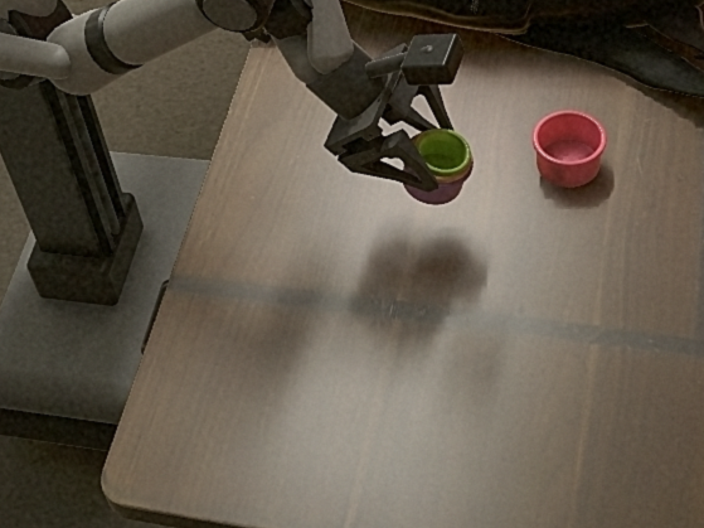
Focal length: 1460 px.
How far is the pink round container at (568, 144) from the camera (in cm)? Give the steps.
Actual span ≈ 7.3 cm
Edge pixels: (569, 111), (569, 187)
Span in pixels = 187 - 111 = 76 px
Depth = focal length × actual span / span in pixels = 1460 × 7.3 / 76 = 140.2 cm
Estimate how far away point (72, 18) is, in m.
1.415
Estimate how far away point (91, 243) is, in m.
2.124
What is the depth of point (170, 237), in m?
2.262
